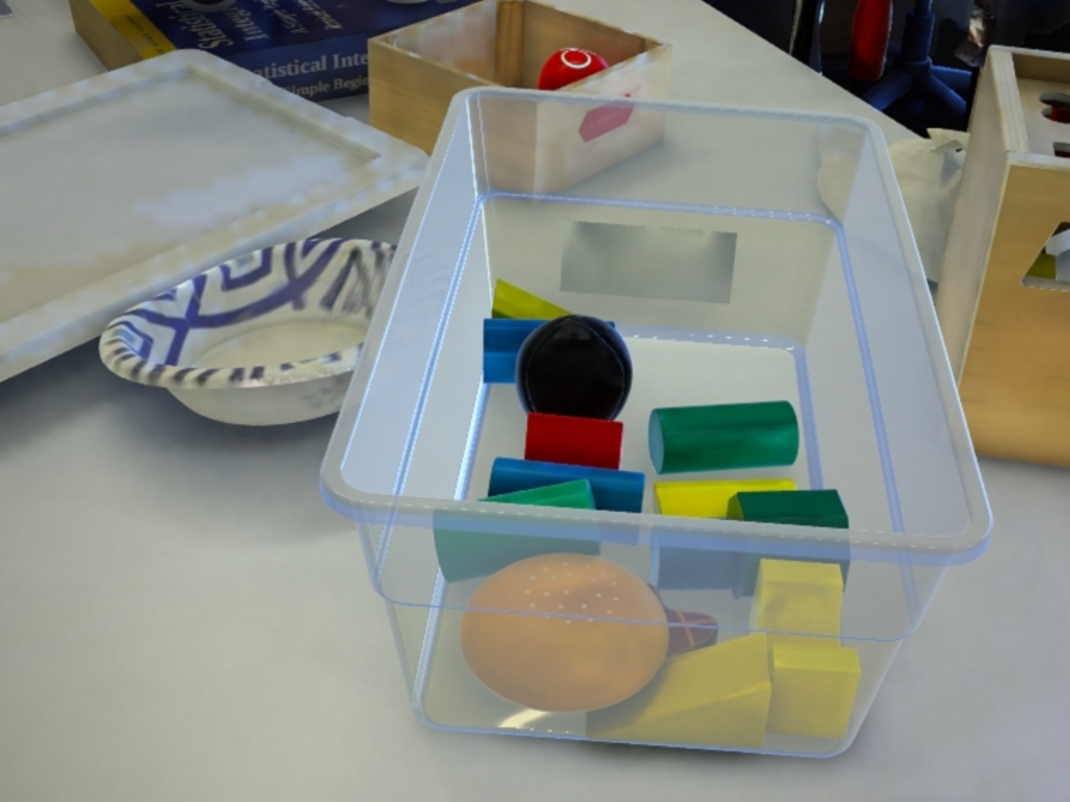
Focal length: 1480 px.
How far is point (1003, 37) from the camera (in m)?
0.909
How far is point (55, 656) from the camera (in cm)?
52.6
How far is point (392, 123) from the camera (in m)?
0.898
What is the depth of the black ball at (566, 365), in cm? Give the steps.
Real size ≈ 5.0 cm
Edge pixels: (516, 362), (632, 370)
Size in pixels = √((632 - 516)² + (370 - 362)²) = 116 px
Depth = focal length · real size / size in pixels = 1480 · 5.0 / 116 = 63.8 cm
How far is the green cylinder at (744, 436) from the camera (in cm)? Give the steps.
Real size ≈ 6.4 cm
Edge pixels: (648, 442), (799, 433)
Size in pixels = √((799 - 648)² + (442 - 433)²) = 151 px
Depth = focal length · real size / size in pixels = 1480 · 6.4 / 151 = 62.7 cm
